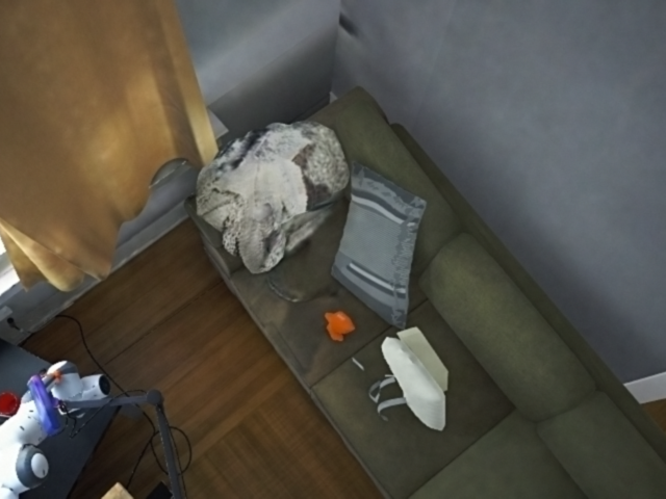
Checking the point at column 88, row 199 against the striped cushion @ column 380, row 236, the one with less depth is the point at column 88, row 199.
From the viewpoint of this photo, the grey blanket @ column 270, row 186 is 2.70 metres away.
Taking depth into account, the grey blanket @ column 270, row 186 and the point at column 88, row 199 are 0.67 metres apart.
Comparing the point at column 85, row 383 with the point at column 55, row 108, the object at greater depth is the point at column 85, row 383.
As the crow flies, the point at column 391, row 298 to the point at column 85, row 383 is 1.15 metres.
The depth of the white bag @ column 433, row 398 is 2.52 metres.
